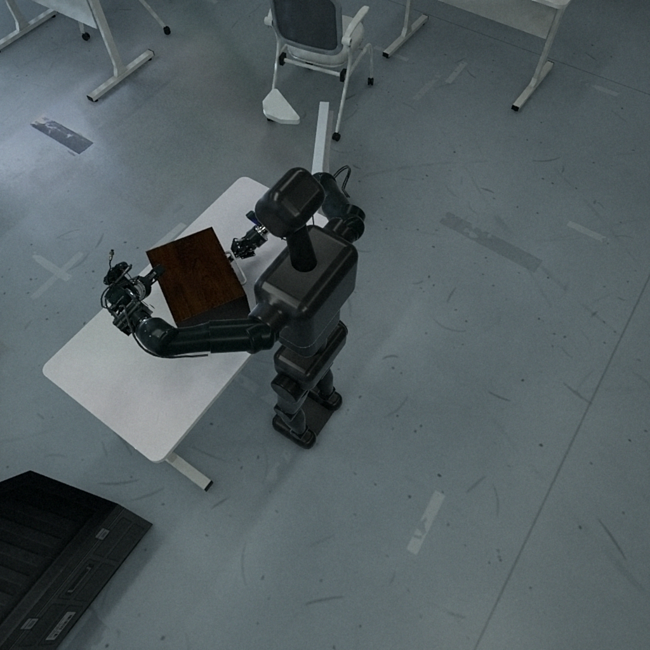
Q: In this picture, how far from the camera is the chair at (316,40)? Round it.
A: About 314 cm.
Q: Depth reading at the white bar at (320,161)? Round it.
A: The depth is 275 cm.
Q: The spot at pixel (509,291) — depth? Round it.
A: About 295 cm.
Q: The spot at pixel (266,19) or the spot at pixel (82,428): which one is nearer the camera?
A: Pretty sure it's the spot at pixel (82,428).
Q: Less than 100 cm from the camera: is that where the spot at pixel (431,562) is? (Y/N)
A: N
